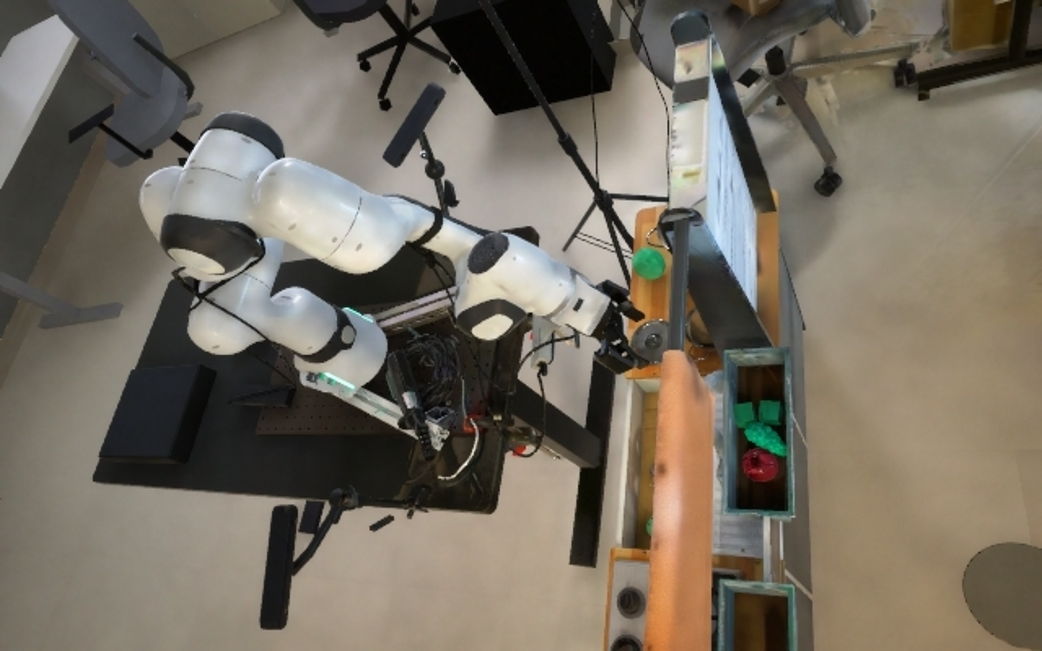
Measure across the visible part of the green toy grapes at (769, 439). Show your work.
Real size ≈ 7.6 cm
Edges: (742, 426), (786, 447)
Size in pixels = sqrt((786 - 742)^2 + (447 - 426)^2) = 49 px
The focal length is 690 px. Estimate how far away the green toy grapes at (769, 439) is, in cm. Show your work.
Depth = focal length * real size / size in pixels = 690 * 7.6 / 49 = 107.0 cm
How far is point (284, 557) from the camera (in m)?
1.02
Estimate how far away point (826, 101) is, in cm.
210.8
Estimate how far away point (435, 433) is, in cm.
130.1
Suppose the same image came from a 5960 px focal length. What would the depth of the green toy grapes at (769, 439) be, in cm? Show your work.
Depth = focal length * real size / size in pixels = 5960 * 7.6 / 49 = 924.4 cm
